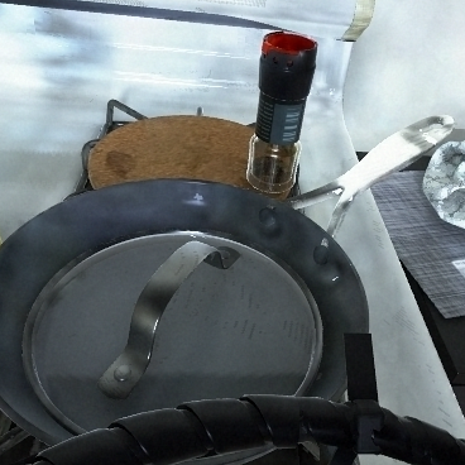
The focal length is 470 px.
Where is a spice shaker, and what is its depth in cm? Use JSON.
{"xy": [288, 68], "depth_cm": 32.7}
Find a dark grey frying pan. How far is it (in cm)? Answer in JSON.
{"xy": [3, 356], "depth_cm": 23.2}
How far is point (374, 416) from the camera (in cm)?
10.9
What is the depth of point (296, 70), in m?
0.328
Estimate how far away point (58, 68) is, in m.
0.579
